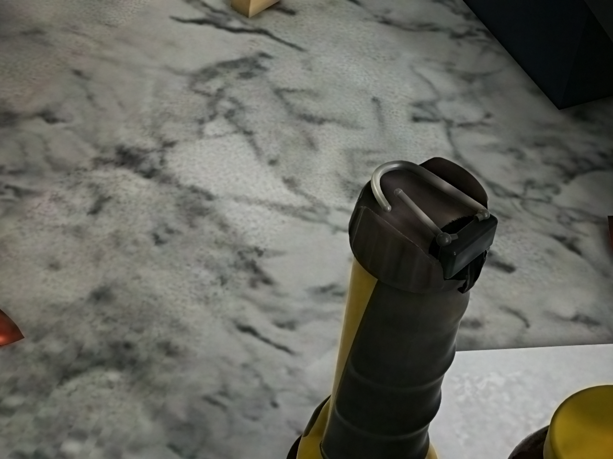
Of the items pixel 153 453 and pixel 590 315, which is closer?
pixel 153 453

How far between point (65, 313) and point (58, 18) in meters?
0.226

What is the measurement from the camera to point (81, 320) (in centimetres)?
87.1

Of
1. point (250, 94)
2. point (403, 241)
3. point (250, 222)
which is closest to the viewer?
point (403, 241)

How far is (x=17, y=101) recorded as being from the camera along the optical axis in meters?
0.978

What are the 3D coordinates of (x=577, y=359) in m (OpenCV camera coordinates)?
(0.129, 0.062, 0.882)

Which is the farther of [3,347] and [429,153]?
[429,153]

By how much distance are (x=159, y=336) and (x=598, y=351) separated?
0.210 meters

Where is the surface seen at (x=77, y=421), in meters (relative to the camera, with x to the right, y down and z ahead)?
(-0.102, 0.086, 0.827)

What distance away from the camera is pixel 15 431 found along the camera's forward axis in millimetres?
819

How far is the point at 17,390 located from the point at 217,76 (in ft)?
0.821

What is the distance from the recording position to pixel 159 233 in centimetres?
91.9

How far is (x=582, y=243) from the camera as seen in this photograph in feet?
3.119

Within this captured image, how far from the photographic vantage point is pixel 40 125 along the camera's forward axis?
0.966 metres

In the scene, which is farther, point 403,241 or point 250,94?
point 250,94

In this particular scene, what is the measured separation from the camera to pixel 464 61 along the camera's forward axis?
3.439 ft

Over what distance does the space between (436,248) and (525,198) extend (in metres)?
0.320

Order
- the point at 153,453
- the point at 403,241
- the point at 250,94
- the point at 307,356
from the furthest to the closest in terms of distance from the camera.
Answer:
the point at 250,94, the point at 307,356, the point at 153,453, the point at 403,241

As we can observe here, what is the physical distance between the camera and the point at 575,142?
1009 millimetres

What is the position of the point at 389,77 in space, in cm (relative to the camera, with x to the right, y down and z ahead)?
(4.6, -8.5, 103.0)

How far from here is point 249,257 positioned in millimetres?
914

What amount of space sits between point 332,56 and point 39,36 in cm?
16.3
